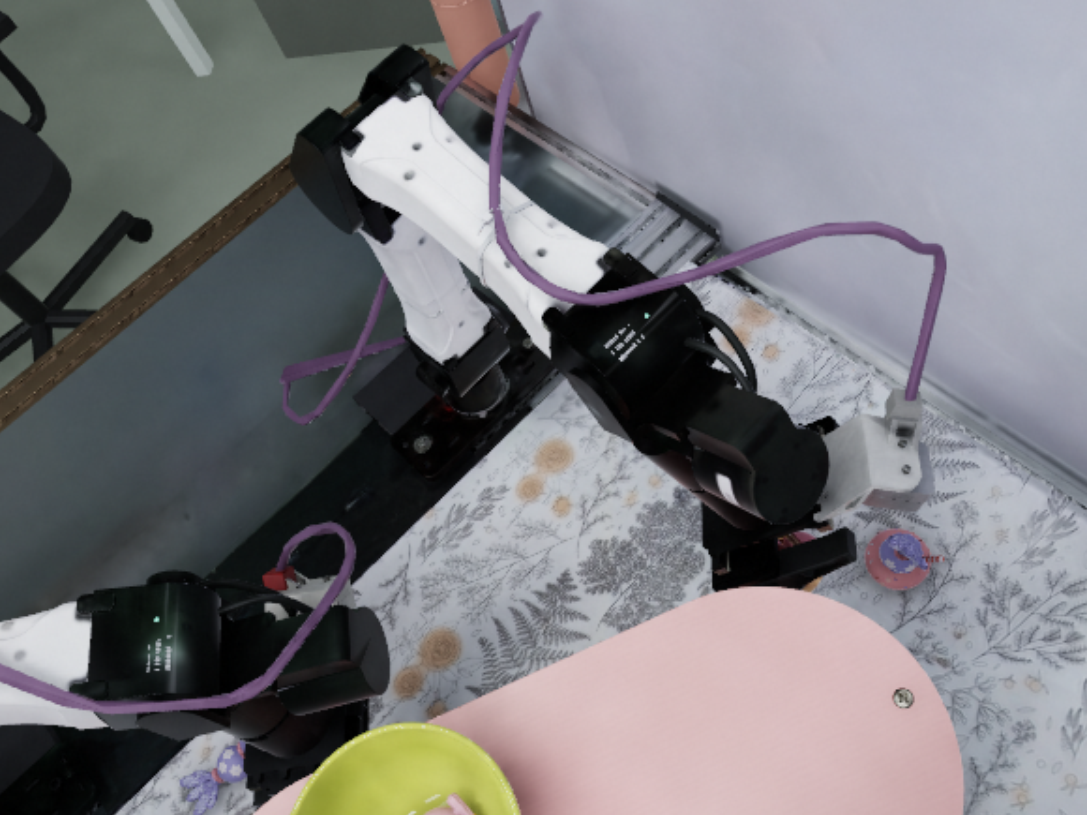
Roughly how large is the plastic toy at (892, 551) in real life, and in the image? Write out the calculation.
True span ≈ 5.4 cm
Endpoints: (875, 534), (921, 580)
Span in pixels = √((921 - 875)² + (580 - 534)²) = 65 px
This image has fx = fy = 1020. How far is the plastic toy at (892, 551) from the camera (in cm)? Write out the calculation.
Depth = focal length · true span / span in pixels = 1020 · 5.4 / 65 = 84.7 cm
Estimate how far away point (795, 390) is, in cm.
100.0
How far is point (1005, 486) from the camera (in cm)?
91.4
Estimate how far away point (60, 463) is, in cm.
114.5
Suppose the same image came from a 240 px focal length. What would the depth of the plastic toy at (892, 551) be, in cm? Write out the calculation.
Depth = focal length · true span / span in pixels = 240 · 5.4 / 65 = 19.9 cm
